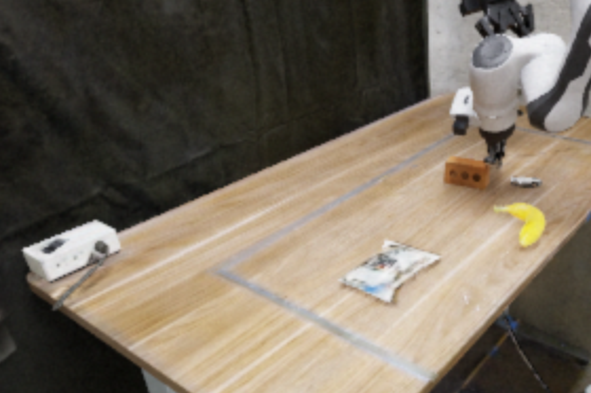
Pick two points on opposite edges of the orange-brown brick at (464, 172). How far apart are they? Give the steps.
True span: about 10.2 cm
Edges: (445, 169), (489, 176)
Span in the image = sqrt((489 - 445)^2 + (176 - 169)^2) = 45 px
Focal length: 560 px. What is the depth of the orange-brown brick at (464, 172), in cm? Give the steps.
Depth = focal length * true span / span in the image = 560 * 10.2 / 45 = 126.9 cm
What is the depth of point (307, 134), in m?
1.524
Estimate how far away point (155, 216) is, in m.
1.221
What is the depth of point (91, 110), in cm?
101.9
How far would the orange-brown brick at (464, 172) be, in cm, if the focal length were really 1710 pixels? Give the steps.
Depth = focal length * true span / span in the image = 1710 * 10.2 / 45 = 387.6 cm
